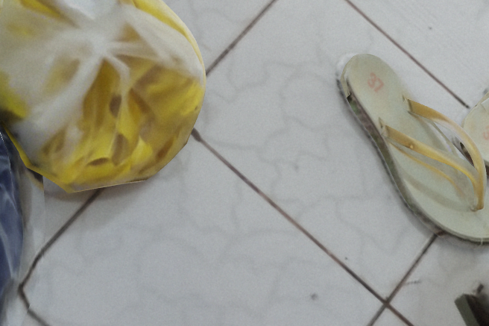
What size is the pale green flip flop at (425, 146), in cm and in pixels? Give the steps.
Physical span ≈ 26.0 cm
Endpoints: (372, 54), (484, 248)
Span in the image = √((484 − 372)² + (248 − 54)²) = 224 px
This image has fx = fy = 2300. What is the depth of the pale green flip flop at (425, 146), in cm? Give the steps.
Depth = focal length × physical span / span in the image = 2300 × 26.0 / 224 = 267.0 cm
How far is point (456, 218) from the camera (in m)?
2.59
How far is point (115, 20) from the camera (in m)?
2.35
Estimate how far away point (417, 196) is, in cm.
257.9
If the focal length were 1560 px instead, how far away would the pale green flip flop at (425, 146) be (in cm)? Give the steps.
Depth = focal length × physical span / span in the image = 1560 × 26.0 / 224 = 181.1 cm
